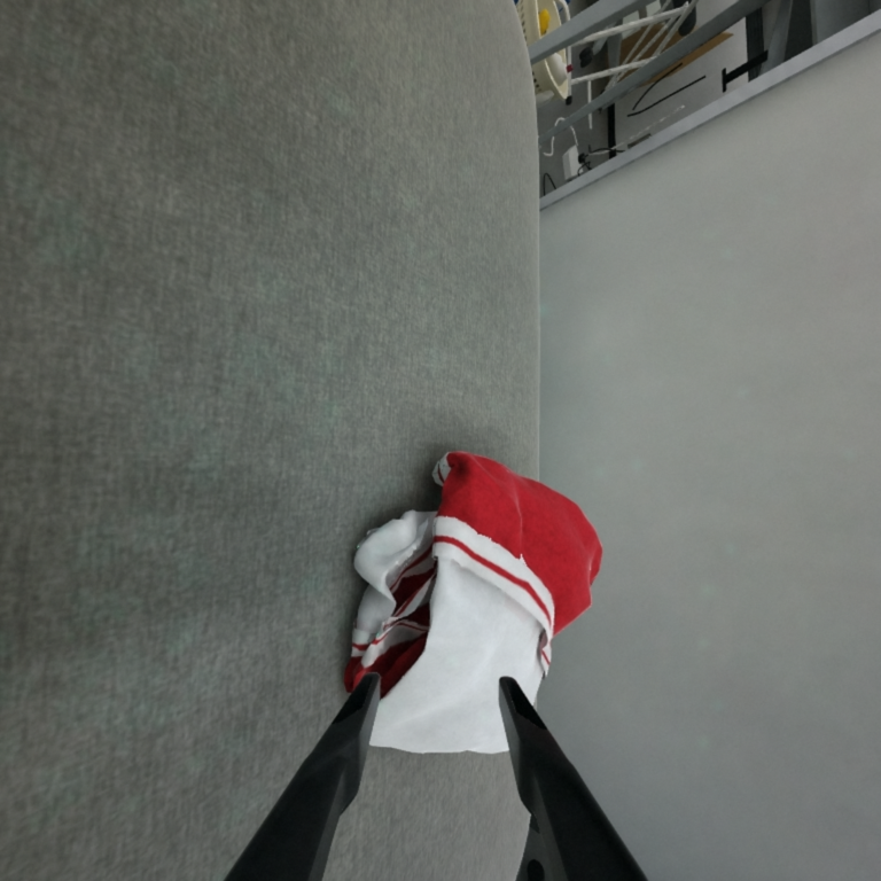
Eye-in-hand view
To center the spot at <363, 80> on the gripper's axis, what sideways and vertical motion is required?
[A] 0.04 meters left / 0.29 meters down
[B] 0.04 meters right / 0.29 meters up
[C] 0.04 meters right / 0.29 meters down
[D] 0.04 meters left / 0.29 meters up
D
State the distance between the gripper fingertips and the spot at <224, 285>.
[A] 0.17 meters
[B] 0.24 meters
A
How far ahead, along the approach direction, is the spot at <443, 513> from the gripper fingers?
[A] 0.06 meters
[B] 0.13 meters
A
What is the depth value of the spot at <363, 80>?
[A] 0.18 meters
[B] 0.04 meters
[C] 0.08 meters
A
